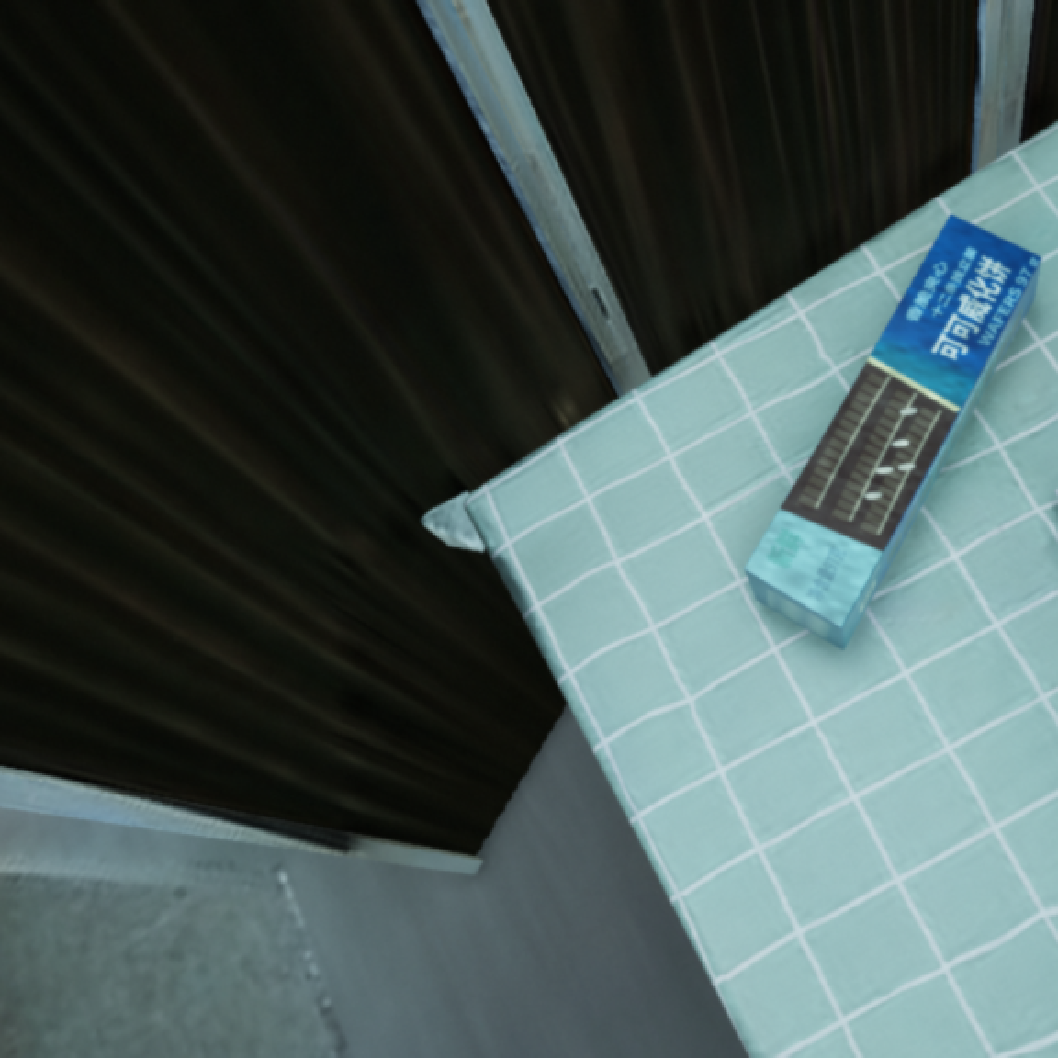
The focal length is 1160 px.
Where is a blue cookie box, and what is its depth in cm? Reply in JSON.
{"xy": [906, 414], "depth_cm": 51.9}
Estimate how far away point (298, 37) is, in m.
0.606
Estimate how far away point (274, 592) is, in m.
0.772
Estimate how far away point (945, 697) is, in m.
0.513
